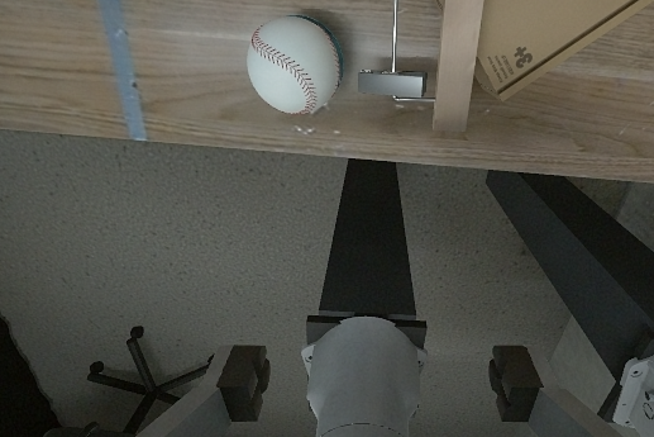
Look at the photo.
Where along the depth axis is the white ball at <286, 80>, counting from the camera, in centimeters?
25.9

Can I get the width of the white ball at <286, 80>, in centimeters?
6.9

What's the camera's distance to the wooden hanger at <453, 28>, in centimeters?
26.5

